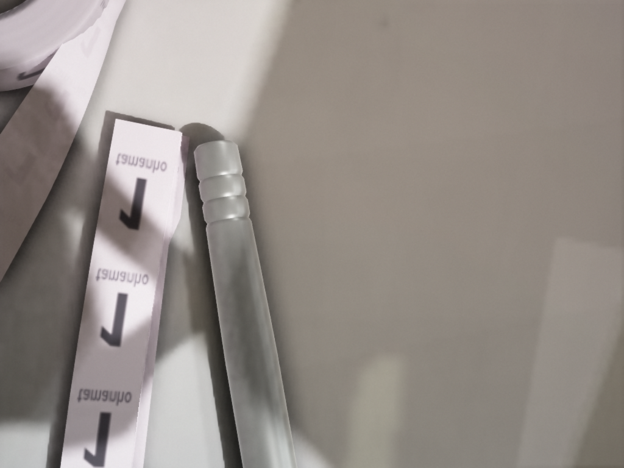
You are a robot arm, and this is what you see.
Estimate how far the white printed label strip at column 136, row 254 lies from the spot at pixel column 162, row 426 in the physical scene.
(a) 40mm
(b) 18mm
Answer: (a)
Give me the depth of the spot at pixel column 616, row 245.
(a) 183mm
(b) 315mm
Answer: (a)
What's the depth of the white printed label strip at column 136, row 254 in this frame?
(a) 87mm
(b) 49mm
(c) 155mm
Answer: (c)
At what distance from the camera does the spot at pixel column 480, row 56 appear?
(a) 462mm
(b) 179mm
(c) 288mm
Answer: (b)
Which is closest to the camera between the spot at pixel column 483, row 113 and the spot at pixel column 19, row 431?
(a) the spot at pixel column 483, row 113
(b) the spot at pixel column 19, row 431
Answer: (b)
Which lies at the greater depth: the spot at pixel column 162, row 426 or the spot at pixel column 607, row 41?
(a) the spot at pixel column 607, row 41
(b) the spot at pixel column 162, row 426
Answer: (a)
